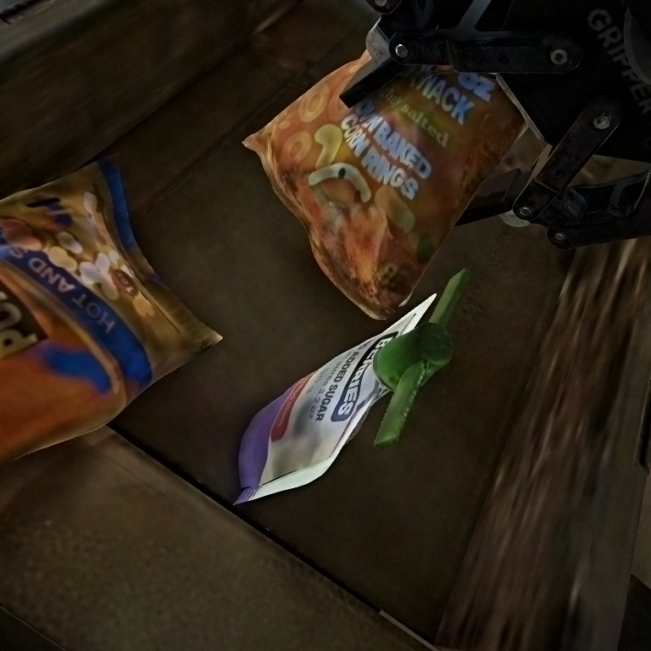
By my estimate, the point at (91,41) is 25.0 cm from the camera.
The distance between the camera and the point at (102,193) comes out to 25.3 cm.
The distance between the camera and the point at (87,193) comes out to 24.9 cm.
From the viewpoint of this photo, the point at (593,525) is 20.8 cm away.
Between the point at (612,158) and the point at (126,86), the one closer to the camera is the point at (126,86).
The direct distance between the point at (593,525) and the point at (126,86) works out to 29.8 cm.
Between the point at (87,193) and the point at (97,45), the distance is 7.0 cm.
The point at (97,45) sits 25.5 cm from the camera.
